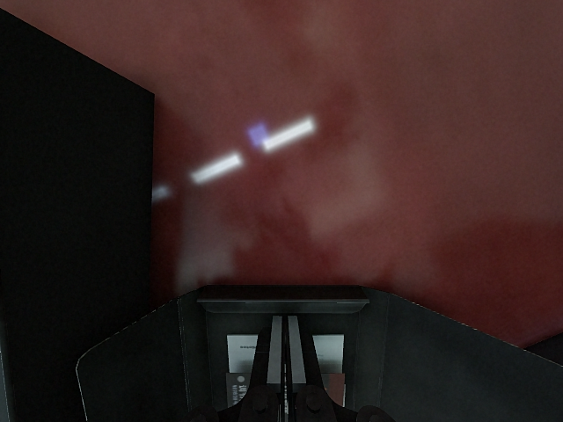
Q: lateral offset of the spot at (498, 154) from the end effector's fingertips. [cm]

right 11.3

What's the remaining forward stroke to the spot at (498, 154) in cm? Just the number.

1.5

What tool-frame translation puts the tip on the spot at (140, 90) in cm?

left 6.8, up 12.6 and forward 0.8

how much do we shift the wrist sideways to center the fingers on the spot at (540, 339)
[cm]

right 16.0

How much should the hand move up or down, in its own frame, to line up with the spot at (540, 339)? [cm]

down 1.4

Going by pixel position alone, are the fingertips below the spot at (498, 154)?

yes

